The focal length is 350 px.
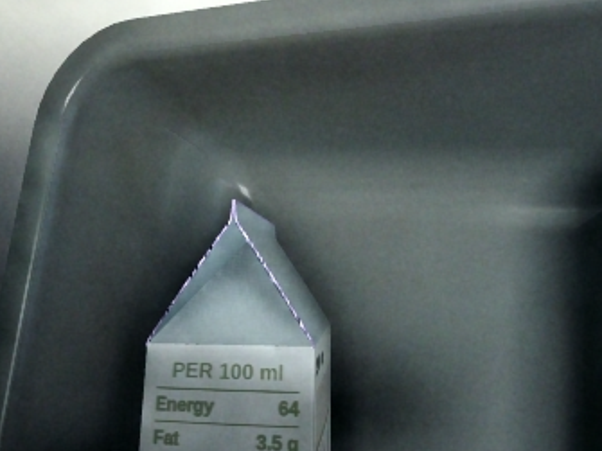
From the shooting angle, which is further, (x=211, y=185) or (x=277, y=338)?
(x=211, y=185)

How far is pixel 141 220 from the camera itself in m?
0.09

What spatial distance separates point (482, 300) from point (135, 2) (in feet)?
0.36

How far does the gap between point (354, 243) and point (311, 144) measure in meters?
0.03

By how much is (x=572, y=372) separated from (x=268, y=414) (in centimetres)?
7.7

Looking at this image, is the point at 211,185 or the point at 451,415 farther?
the point at 211,185

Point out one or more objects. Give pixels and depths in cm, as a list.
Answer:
- white milk box (227, 426): 7.2 cm

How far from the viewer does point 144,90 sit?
0.267 feet

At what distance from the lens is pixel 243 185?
0.12 m

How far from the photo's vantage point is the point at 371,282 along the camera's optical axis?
10.4 centimetres

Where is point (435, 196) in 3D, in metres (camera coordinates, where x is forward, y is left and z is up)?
(0.099, -0.040, 0.008)

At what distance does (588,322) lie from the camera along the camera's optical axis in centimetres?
8.4

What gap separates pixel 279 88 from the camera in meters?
0.07

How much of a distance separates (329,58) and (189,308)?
0.06m

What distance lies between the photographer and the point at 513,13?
0.156ft

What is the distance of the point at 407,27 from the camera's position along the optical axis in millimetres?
53

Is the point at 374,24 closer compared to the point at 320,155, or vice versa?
the point at 374,24

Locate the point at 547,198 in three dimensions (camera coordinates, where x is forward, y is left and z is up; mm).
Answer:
(89, -67, 7)
